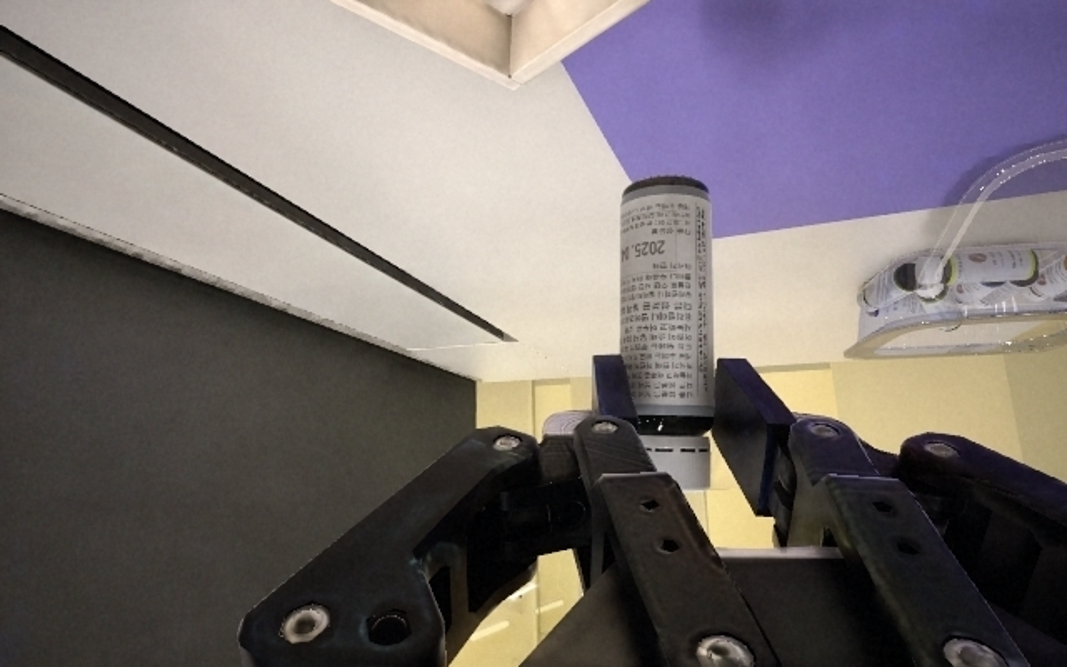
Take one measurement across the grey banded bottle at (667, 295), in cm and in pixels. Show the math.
Real span ≈ 6.4 cm
Edge pixels: (667, 175), (667, 435)
Apparent span = 435 − 175 = 260 px
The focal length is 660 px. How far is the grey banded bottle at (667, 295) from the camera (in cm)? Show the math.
Distance = focal length × real span ÷ apparent span = 660 × 6.4 ÷ 260 = 16.2 cm
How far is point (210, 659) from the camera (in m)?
0.549
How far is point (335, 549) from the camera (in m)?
0.090
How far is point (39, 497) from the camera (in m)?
0.426
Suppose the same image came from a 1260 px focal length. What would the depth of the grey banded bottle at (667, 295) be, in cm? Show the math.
Distance = focal length × real span ÷ apparent span = 1260 × 6.4 ÷ 260 = 31.0 cm
